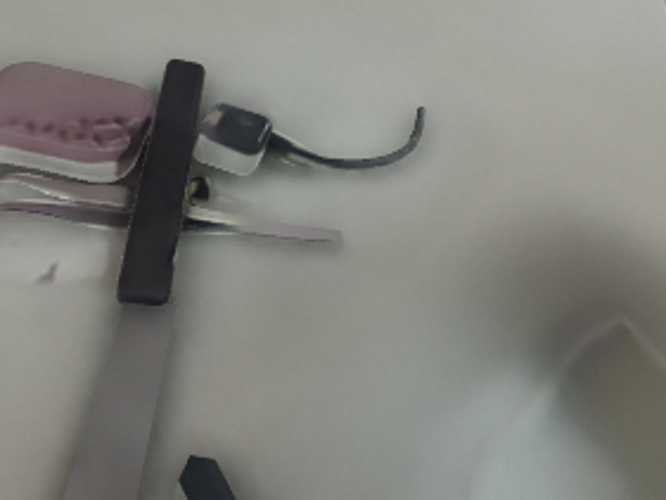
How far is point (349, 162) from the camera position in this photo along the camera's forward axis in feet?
0.885

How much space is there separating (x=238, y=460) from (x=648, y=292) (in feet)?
0.565

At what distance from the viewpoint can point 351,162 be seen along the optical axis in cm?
27.0

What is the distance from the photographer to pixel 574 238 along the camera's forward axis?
28.2 cm

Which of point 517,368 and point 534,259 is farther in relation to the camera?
point 534,259

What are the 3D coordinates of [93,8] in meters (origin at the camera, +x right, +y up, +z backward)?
(-0.102, 0.105, -0.294)

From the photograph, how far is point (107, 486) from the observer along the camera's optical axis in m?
0.176

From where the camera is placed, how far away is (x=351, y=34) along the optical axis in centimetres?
33.3

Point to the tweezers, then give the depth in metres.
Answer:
[55, 188], 0.221 metres

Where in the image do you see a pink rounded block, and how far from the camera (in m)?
(93, 114), 0.243 m

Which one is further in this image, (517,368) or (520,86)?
(520,86)

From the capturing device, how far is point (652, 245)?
0.291 meters

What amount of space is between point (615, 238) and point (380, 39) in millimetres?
145

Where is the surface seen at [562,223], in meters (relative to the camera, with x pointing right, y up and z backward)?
(0.095, 0.012, -0.285)

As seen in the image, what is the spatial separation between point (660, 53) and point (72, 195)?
1.147 feet

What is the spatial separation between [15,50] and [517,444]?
228 millimetres

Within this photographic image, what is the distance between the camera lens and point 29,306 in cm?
20.4

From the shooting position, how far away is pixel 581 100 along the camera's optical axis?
0.349 m

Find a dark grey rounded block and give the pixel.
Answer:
(240, 148)
